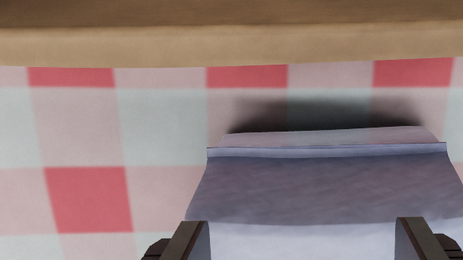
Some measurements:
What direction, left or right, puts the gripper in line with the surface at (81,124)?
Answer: Left
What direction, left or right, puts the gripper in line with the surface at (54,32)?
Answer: Left
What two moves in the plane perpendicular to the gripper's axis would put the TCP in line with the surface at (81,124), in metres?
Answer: Left 0.108 metres, up 0.011 metres
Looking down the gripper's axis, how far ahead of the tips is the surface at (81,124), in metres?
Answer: Approximately 0.125 metres
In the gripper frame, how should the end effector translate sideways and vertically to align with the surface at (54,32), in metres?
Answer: Left 0.067 metres, up 0.060 metres
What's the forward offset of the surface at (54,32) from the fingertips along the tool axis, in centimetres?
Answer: Approximately 1.3 centimetres
